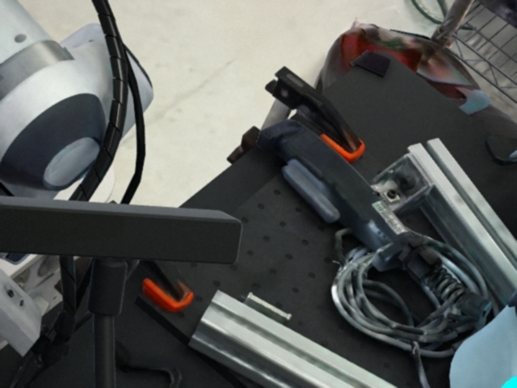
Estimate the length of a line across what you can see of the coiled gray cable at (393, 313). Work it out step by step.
True size ≈ 12.1 cm
Edge pixels: (336, 275), (453, 352)
Size in pixels = √((453 − 336)² + (352 − 275)²) = 140 px
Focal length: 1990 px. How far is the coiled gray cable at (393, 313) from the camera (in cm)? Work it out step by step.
Distance = focal length × true size ÷ size in pixels = 1990 × 12.1 ÷ 140 = 172.0 cm
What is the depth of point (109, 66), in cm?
141.3
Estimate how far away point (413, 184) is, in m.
1.794
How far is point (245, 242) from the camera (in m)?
1.721
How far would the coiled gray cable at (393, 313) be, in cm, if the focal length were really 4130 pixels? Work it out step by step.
Distance = focal length × true size ÷ size in pixels = 4130 × 12.1 ÷ 140 = 356.9 cm
